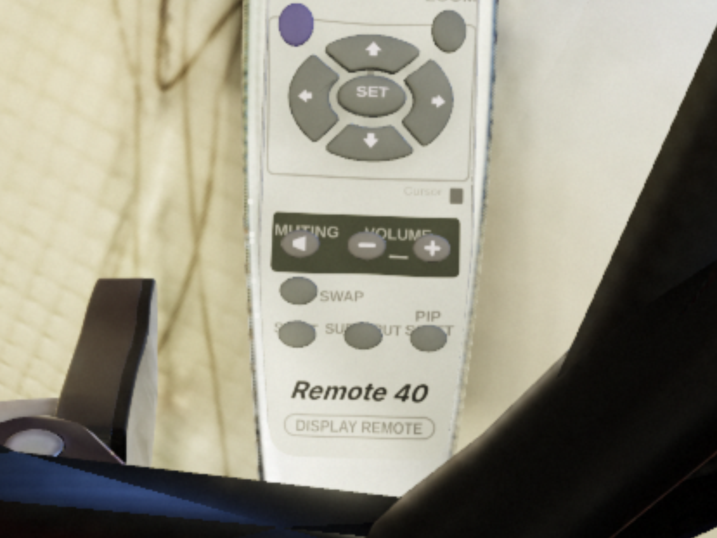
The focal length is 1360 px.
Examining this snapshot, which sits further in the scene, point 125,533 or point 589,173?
point 589,173

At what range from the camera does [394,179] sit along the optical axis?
247 millimetres

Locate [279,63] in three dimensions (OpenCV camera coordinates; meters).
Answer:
(-0.014, -0.038, 0.245)

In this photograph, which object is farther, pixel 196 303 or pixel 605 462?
pixel 196 303

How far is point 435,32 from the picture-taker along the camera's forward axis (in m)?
0.247

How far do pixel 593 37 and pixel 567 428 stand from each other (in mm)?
249

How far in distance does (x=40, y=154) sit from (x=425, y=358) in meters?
0.086

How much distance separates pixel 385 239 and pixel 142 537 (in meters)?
0.206

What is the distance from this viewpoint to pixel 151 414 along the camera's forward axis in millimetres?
145

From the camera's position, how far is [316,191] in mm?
246

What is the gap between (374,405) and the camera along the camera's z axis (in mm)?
248

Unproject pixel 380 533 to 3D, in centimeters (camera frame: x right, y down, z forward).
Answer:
(0.1, 0.8, 4.3)

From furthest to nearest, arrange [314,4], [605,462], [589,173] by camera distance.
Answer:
[589,173] → [314,4] → [605,462]

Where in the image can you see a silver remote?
(348, 44)

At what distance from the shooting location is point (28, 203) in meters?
0.269

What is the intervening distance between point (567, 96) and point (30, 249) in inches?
4.45

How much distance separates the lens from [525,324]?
273mm

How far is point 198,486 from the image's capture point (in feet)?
0.141
